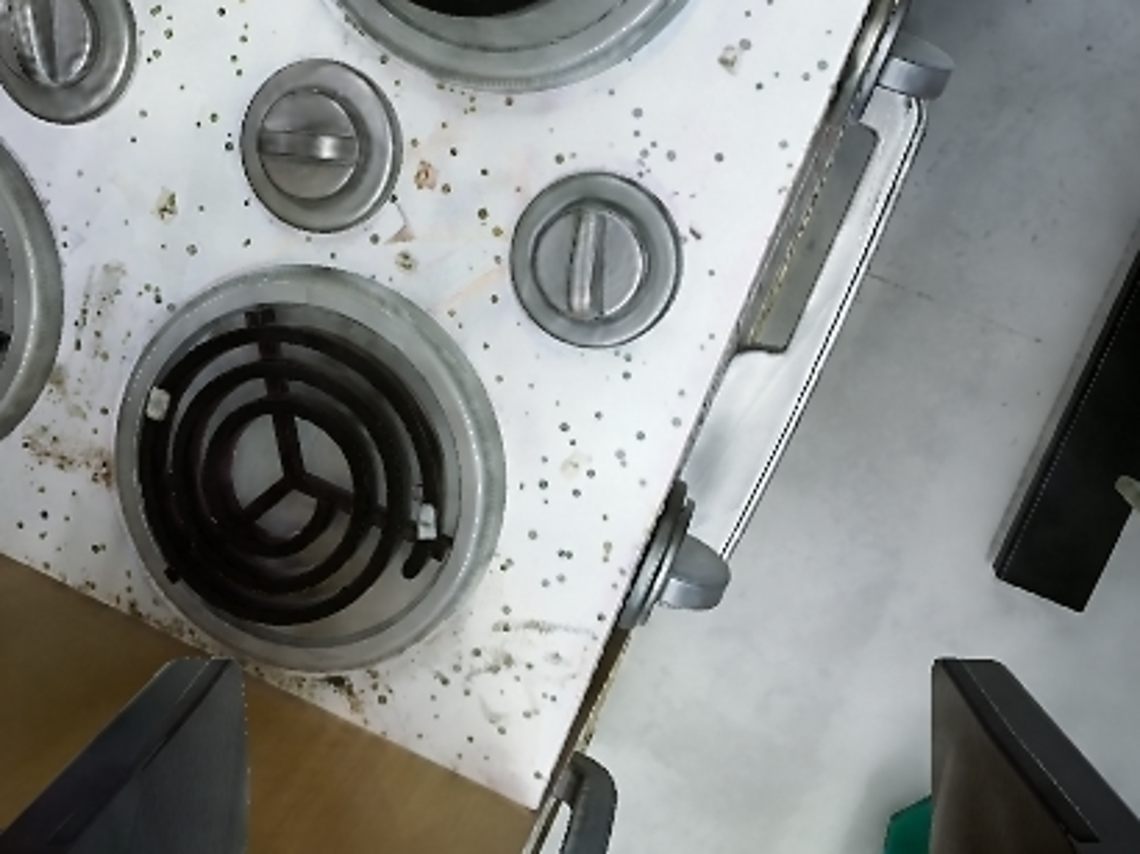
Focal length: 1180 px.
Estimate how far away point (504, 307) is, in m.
0.37
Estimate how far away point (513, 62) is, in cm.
34.5
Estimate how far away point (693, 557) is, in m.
0.42
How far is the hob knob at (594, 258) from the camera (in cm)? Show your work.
True span ≈ 3.4 cm
Edge pixels: (550, 303), (631, 222)
Apparent span = √((631 - 550)² + (303 - 222)²) = 115 px
Distance from the camera = focal length × true span / apparent span = 1180 × 3.4 / 115 = 34.9 cm
